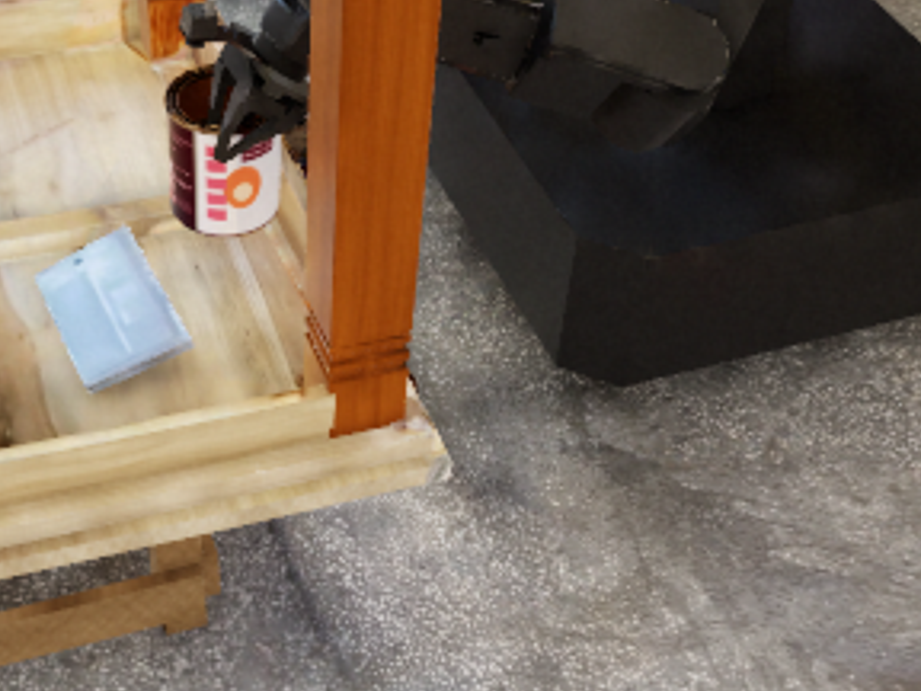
Quick check: the translucent plastic case located at x=123, y=315 wider than 0.24 feet?

yes

What's the straight distance from the wooden structure located at x=187, y=580 over to the translucent plastic case located at x=123, y=315? A rough figure will do.

1 foot

From this vantage point, how far off is the translucent plastic case located at x=123, y=315? A rough figure will do.

5 feet

